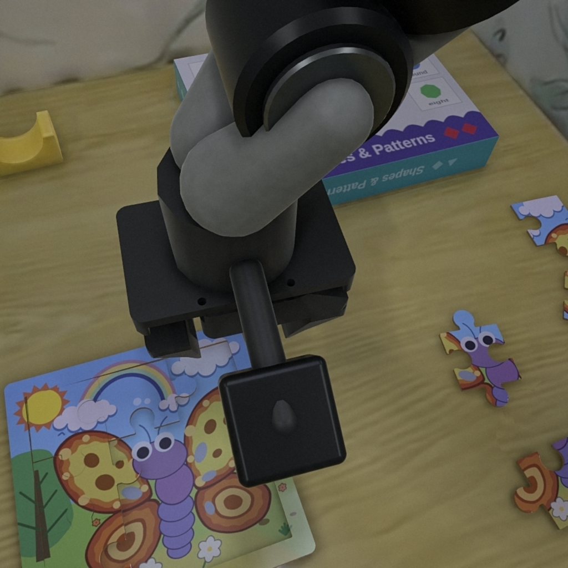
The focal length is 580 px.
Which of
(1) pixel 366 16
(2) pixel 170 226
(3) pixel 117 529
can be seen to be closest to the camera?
(1) pixel 366 16

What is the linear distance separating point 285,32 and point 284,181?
45 mm

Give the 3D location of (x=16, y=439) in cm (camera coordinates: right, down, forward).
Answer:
(-15.6, 9.1, 33.8)

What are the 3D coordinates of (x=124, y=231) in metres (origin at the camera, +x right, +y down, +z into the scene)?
(-0.075, -0.025, 0.270)

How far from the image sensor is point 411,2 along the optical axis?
15.8 centimetres

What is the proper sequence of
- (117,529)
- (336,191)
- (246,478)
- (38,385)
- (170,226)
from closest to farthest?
1. (246,478)
2. (170,226)
3. (117,529)
4. (38,385)
5. (336,191)

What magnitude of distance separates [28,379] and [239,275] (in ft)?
0.66

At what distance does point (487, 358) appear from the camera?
0.39 m

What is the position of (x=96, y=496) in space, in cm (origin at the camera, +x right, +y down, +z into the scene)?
(-10.5, 11.9, 32.3)

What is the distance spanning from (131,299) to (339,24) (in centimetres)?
14.6

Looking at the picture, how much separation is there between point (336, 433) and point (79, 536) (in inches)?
7.08

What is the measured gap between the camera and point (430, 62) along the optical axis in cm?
50.7

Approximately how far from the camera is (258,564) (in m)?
0.31

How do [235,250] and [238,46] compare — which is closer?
[238,46]

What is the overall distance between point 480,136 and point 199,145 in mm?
321

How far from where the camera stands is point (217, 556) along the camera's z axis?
12.29 inches

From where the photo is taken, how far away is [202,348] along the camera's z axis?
0.38 meters

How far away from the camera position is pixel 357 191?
0.45 m

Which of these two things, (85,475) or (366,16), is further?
(85,475)

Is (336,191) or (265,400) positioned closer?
(265,400)

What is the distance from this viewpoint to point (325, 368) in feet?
0.72

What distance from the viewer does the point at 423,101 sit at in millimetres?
478

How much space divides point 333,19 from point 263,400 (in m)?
0.13
